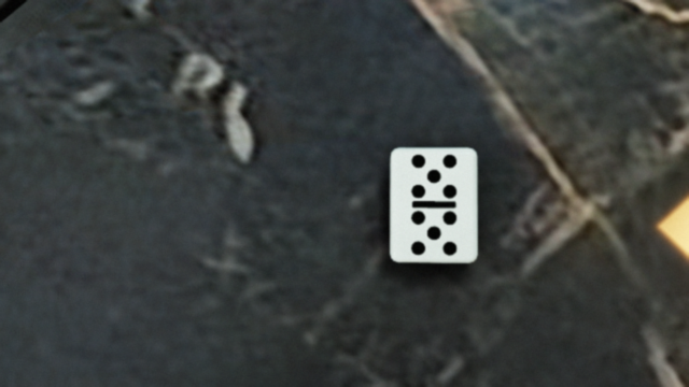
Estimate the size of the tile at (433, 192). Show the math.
Real span ≈ 2.9 cm
Edge pixels: (433, 147), (433, 263)
Apparent span = 263 − 147 = 116 px
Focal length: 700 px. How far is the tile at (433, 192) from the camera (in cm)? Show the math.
Distance from the camera = focal length × real span ÷ apparent span = 700 × 2.9 ÷ 116 = 17.5 cm
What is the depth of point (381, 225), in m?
0.19
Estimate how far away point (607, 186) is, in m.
0.19
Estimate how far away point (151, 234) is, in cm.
19.3
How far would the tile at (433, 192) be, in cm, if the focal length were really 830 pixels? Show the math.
Distance from the camera = focal length × real span ÷ apparent span = 830 × 2.9 ÷ 116 = 20.8 cm
